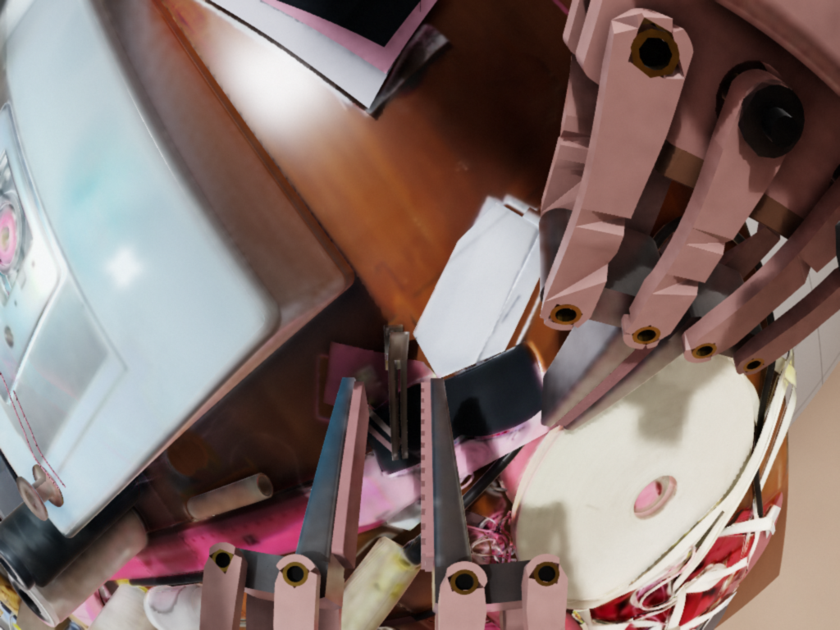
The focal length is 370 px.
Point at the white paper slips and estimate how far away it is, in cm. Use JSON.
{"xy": [472, 276], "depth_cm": 15.6}
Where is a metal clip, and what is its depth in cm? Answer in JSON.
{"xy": [394, 353], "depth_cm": 15.3}
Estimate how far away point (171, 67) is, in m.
0.089
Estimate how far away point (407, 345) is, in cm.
15.4
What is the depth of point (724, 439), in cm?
16.3
